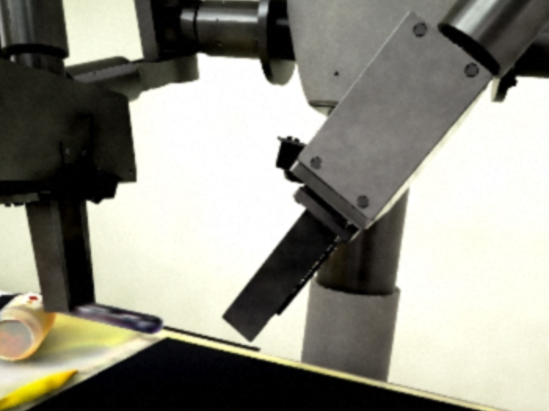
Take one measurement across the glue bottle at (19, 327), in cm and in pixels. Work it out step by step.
Actual size: about 6.1 cm
Edges: (3, 309), (37, 347)
Size in pixels = sqrt((37 - 3)^2 + (347 - 309)^2) = 51 px
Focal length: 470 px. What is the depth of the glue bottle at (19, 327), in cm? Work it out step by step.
Distance from the camera = focal length * actual size / size in pixels = 470 * 6.1 / 51 = 56.2 cm
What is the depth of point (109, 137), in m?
0.42
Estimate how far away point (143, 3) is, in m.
0.79
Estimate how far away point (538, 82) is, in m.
1.62
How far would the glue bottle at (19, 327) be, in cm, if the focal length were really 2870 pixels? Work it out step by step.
Distance from the camera = focal length * actual size / size in pixels = 2870 * 6.1 / 51 = 343.3 cm
